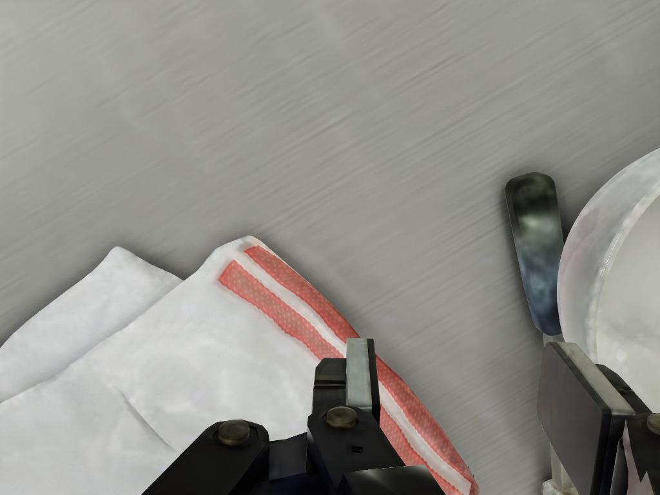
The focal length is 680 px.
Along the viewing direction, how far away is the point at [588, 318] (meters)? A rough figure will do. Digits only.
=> 0.23
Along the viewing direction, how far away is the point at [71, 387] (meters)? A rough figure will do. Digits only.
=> 0.26
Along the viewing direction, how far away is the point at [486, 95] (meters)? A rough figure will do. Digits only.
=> 0.29
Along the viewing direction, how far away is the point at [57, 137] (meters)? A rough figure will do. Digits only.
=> 0.27
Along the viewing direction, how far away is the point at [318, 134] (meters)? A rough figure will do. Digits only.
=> 0.28
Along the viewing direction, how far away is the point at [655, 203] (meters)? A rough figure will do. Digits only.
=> 0.30
